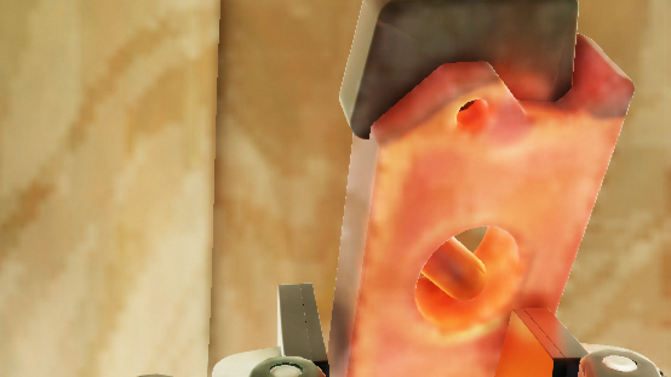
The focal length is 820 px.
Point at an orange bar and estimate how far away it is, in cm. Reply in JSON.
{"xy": [452, 73], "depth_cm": 12.4}
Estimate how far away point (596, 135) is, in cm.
13.2
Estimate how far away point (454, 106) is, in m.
0.124
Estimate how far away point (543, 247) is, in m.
0.146
